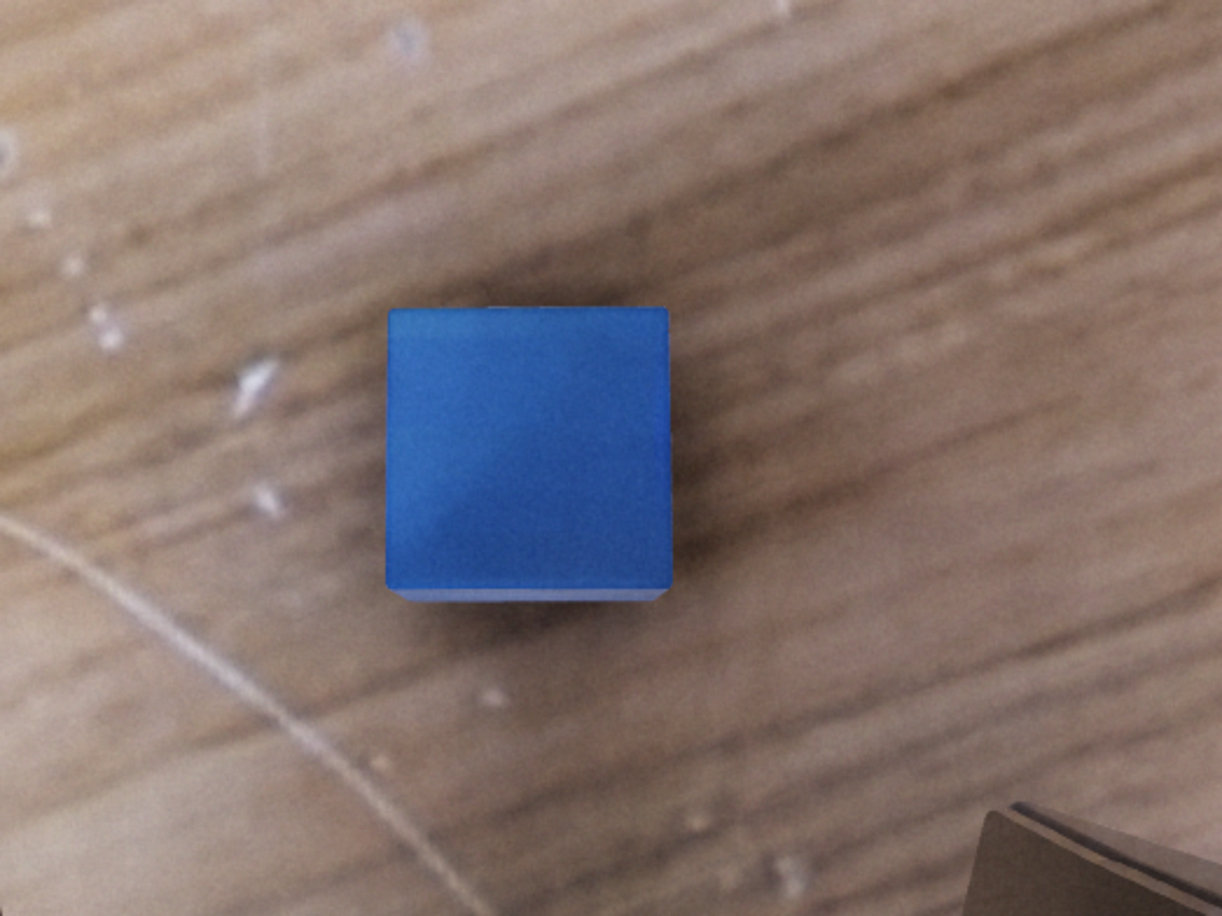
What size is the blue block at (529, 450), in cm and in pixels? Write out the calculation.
True size ~ 2.7 cm
Edge pixels: (529, 306), (529, 600)
Size in the image = 600 - 306 = 294 px
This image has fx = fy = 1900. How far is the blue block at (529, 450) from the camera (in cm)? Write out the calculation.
Distance = focal length * true size / size in the image = 1900 * 2.7 / 294 = 17.4 cm
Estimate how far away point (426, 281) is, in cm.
19.9
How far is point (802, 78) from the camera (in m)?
0.201
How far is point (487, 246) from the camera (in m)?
0.200
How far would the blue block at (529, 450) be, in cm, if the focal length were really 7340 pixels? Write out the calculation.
Distance = focal length * true size / size in the image = 7340 * 2.7 / 294 = 67.4 cm
